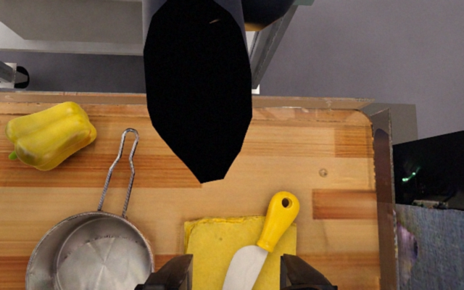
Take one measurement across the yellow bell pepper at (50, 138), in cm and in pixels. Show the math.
Physical size ≈ 4.8 cm
Edges: (41, 110), (59, 164)
Size in the image = √((59 - 41)² + (164 - 110)²) = 57 px
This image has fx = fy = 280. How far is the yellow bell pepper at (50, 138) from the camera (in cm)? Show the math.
Distance from the camera = focal length · physical size / size in the image = 280 · 4.8 / 57 = 23.6 cm
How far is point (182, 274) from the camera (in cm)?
14.1
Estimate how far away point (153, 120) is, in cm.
1.8
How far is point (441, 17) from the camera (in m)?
0.926
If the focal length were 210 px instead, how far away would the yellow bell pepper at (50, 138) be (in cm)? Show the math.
Distance from the camera = focal length · physical size / size in the image = 210 · 4.8 / 57 = 17.7 cm
